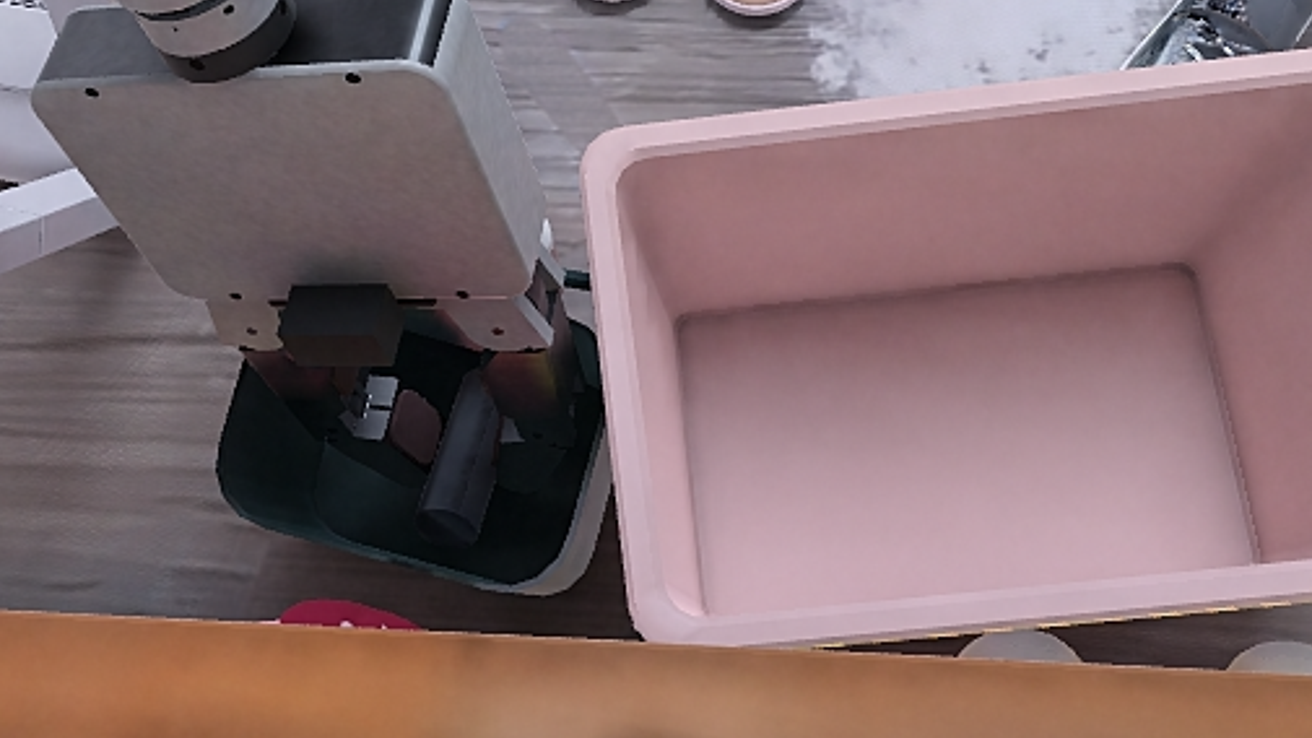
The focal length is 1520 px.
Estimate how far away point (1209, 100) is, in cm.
60.7
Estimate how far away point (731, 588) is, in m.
0.746
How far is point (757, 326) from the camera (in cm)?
78.5
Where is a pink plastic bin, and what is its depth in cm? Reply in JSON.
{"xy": [1198, 227], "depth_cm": 72.8}
